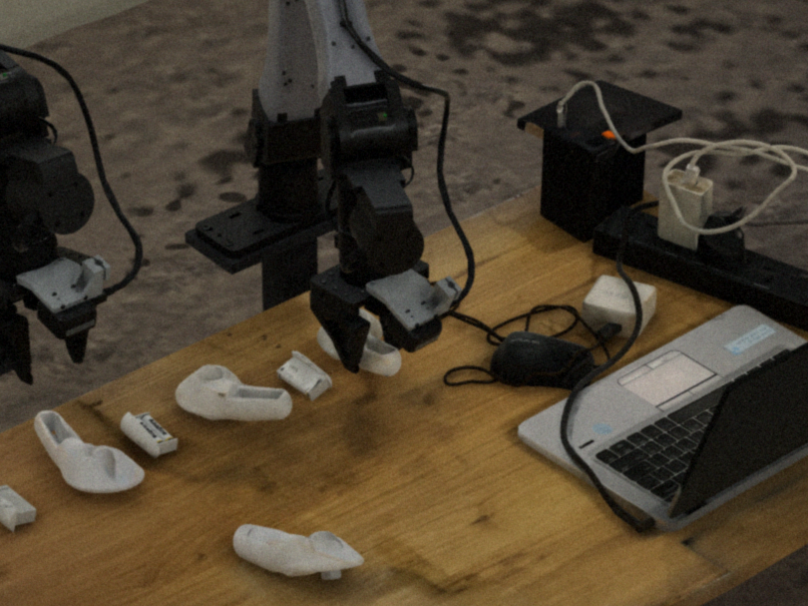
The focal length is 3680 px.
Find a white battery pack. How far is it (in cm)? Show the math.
Location: (143, 432)
Edges: (126, 412), (167, 452)
Apparent size = sqrt((167 - 126)**2 + (452 - 412)**2) = 57 px
True size ~ 5.6 cm
Depth = focal length * true size / apparent size = 3680 * 5.6 / 57 = 361.5 cm
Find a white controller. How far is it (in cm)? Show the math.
Location: (83, 459)
Edges: (67, 484), (91, 444)
Apparent size = sqrt((91 - 67)**2 + (484 - 444)**2) = 47 px
True size ~ 4.6 cm
Depth = focal length * true size / apparent size = 3680 * 4.6 / 47 = 360.2 cm
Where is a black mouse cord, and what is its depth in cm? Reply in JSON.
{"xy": [572, 326], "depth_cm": 366.1}
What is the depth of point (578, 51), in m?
4.53
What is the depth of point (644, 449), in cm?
347.4
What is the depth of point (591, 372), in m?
3.57
